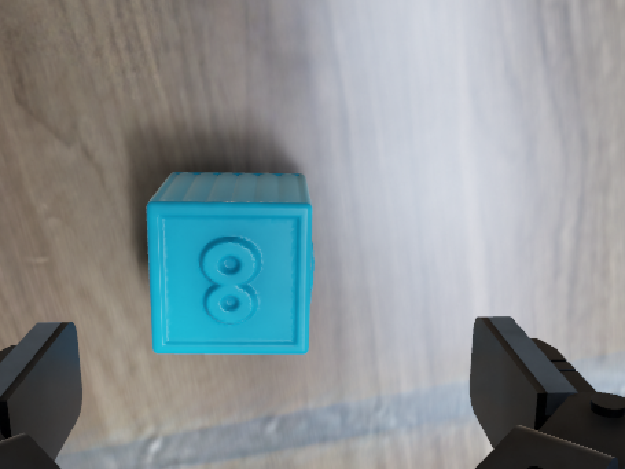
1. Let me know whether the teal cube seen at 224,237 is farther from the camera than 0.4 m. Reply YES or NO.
NO
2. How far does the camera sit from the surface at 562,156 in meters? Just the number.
0.278
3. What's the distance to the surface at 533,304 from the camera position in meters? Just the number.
0.296
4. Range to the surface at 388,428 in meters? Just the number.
0.309
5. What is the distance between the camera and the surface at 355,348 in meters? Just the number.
0.297
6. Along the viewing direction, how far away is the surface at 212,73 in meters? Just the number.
0.262
